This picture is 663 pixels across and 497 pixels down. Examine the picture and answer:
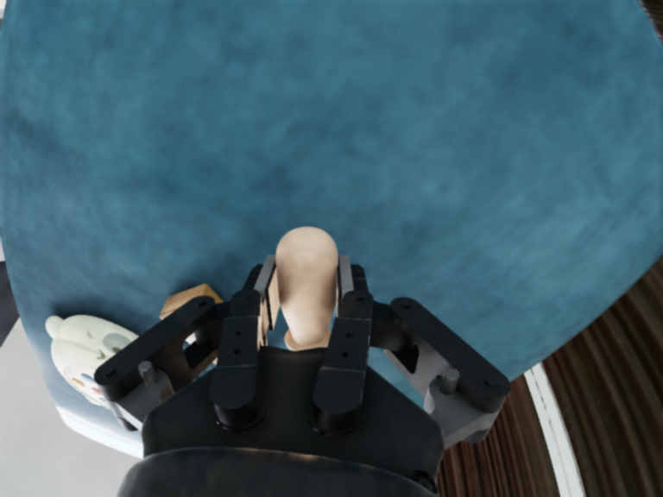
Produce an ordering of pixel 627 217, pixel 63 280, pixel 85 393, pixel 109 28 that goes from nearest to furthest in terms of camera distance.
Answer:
pixel 109 28 → pixel 627 217 → pixel 63 280 → pixel 85 393

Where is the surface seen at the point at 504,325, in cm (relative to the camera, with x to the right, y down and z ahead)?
(19.5, 8.7, 33.8)

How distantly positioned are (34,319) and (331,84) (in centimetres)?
52.4

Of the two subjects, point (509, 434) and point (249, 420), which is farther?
point (509, 434)

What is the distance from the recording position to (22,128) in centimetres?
18.9

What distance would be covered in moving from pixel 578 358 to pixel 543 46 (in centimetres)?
48.5

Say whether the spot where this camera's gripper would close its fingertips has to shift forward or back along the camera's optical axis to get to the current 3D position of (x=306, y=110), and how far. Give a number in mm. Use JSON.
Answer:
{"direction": "forward", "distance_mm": 30}

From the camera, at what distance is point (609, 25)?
0.142 meters

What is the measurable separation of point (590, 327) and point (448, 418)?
51.2 cm

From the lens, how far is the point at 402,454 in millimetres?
69

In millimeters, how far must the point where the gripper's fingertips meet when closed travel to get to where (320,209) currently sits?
88

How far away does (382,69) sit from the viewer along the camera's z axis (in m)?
0.183

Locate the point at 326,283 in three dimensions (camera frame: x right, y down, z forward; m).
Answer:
(-0.002, 0.016, 0.152)

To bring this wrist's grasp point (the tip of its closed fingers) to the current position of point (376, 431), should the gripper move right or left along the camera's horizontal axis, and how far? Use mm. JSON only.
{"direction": "right", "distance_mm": 23}

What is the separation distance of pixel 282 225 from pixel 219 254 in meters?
0.064

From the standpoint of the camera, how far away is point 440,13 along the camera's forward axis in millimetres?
159

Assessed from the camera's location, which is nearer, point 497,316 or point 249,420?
point 249,420

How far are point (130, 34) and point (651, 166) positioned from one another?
0.439 metres

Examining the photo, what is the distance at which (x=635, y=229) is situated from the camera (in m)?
0.252

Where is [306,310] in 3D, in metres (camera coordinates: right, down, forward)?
(-0.012, 0.029, 0.154)

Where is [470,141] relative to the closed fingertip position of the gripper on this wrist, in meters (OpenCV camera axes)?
(0.108, -0.089, 0.040)

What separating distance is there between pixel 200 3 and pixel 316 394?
213 mm

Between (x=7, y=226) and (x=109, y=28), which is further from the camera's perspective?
(x=7, y=226)

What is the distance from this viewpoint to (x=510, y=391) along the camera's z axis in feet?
1.856

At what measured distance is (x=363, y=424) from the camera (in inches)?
3.06

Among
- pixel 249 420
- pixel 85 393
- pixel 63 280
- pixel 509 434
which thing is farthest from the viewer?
pixel 509 434

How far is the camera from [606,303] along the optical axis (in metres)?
0.323
